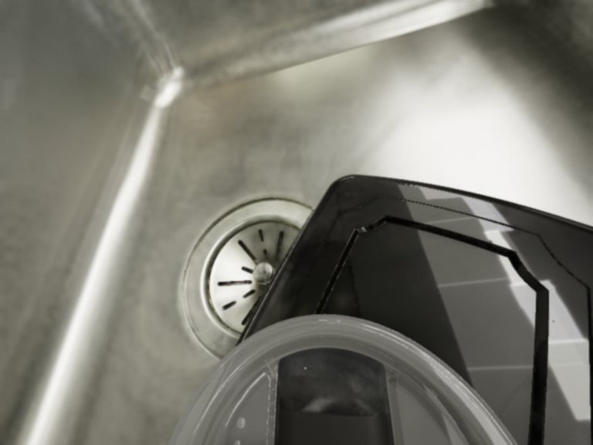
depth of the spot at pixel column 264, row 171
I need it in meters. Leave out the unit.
0.200

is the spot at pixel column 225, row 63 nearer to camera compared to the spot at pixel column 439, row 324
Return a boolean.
False

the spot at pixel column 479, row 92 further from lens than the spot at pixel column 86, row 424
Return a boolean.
True

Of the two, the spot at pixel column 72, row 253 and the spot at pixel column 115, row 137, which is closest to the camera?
spot at pixel column 72, row 253

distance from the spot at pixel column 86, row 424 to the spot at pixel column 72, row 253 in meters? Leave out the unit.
0.106

